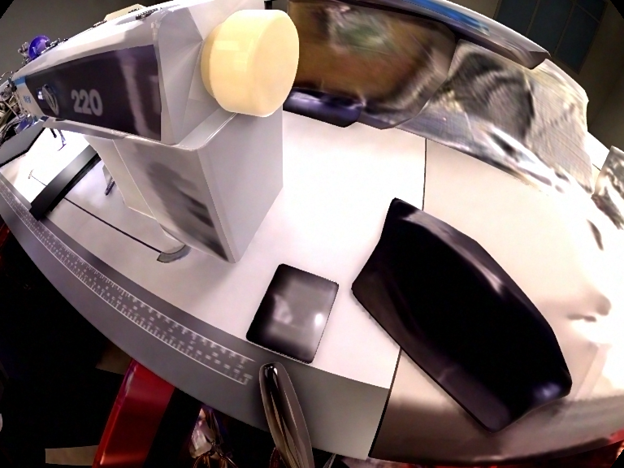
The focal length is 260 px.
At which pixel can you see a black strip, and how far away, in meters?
(81,157), 0.339 meters

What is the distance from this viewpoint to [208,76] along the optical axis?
0.442 feet

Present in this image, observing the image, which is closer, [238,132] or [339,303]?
[238,132]

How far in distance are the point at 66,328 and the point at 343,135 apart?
1060 mm

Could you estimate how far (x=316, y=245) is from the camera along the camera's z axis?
27.9cm

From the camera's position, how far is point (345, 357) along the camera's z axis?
0.704 feet

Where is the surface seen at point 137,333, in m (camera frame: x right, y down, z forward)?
(-0.173, 0.099, 0.207)

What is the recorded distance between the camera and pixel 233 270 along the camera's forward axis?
0.256 meters

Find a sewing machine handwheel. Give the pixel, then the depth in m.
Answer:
(266,65), 0.131 m

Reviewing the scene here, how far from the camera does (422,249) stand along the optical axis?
253 mm

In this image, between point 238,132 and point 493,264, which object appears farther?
point 493,264

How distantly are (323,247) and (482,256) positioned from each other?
18.1 cm

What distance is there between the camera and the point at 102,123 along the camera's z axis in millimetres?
148

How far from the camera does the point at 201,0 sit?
0.101m

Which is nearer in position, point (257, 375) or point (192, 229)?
point (257, 375)

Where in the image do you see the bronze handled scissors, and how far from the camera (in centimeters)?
[218, 447], 35.0 centimeters

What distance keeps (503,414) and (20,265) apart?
52.66 inches

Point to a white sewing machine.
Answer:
[166,137]

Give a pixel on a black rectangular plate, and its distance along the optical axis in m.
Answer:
[294, 327], 0.226 m

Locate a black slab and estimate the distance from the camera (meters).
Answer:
[425,275], 0.240 meters

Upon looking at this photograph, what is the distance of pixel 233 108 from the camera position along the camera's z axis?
0.150 metres

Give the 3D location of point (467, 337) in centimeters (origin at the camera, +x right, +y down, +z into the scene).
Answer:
(14.8, 9.8, 20.4)

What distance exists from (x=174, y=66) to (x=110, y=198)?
0.952ft
